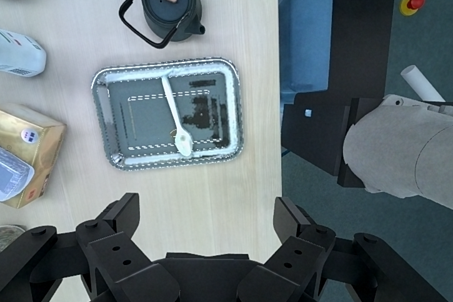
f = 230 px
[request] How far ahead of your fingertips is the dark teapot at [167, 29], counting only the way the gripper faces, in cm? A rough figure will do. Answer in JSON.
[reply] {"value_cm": 26}
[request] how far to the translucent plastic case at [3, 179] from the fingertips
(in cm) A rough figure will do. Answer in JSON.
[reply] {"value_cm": 37}
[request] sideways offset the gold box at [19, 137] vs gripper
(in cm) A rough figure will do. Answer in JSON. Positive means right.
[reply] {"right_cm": -30}
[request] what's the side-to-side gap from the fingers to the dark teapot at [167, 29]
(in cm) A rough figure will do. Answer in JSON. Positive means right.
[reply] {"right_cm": -6}
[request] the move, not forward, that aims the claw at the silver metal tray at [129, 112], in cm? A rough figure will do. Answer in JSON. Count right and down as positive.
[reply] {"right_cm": -14, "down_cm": -5}
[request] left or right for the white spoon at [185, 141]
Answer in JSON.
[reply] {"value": "left"}
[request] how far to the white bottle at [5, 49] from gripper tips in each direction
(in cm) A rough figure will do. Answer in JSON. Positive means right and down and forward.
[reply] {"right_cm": -28, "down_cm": -14, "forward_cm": 21}
